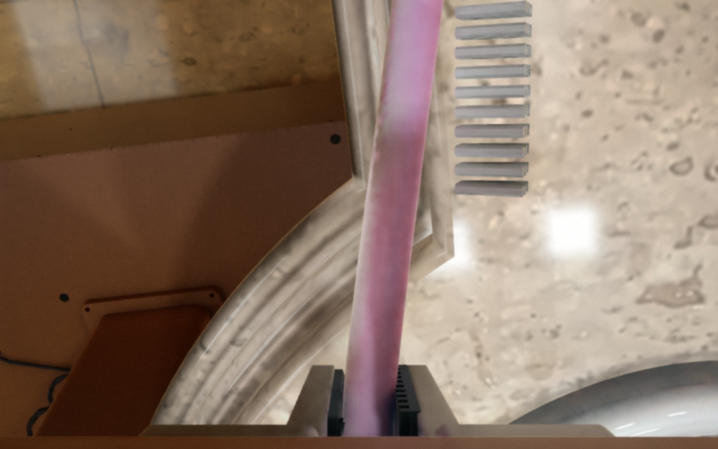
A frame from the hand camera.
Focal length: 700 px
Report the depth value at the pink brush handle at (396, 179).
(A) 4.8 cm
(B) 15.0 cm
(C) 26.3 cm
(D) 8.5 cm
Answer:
B
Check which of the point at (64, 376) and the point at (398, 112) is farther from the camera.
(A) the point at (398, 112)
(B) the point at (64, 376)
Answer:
B
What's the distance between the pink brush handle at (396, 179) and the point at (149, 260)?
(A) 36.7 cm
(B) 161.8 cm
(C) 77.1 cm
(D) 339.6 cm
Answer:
C
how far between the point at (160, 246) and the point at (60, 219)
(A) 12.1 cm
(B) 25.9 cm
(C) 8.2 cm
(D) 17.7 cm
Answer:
A
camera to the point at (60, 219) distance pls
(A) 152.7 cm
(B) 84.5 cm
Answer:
B
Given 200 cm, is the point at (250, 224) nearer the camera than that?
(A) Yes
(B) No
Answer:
A
